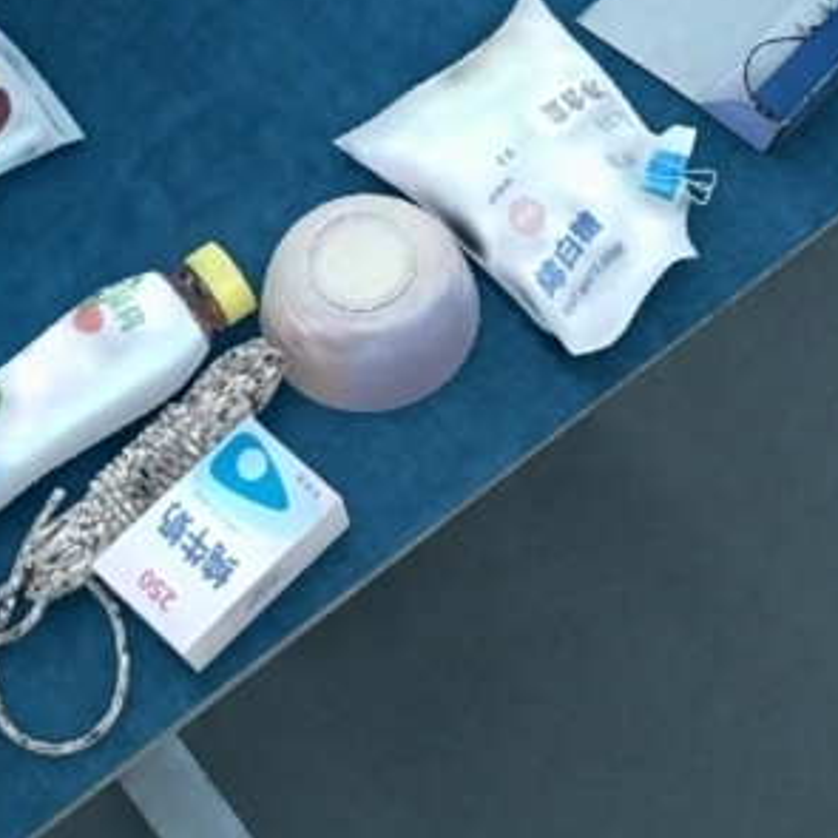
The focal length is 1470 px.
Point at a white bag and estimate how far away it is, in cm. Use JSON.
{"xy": [549, 200], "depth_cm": 73.9}
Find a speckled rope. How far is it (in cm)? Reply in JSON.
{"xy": [220, 401], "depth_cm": 72.4}
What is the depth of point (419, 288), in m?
0.718
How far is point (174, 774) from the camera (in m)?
1.420
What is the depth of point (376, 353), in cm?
72.0
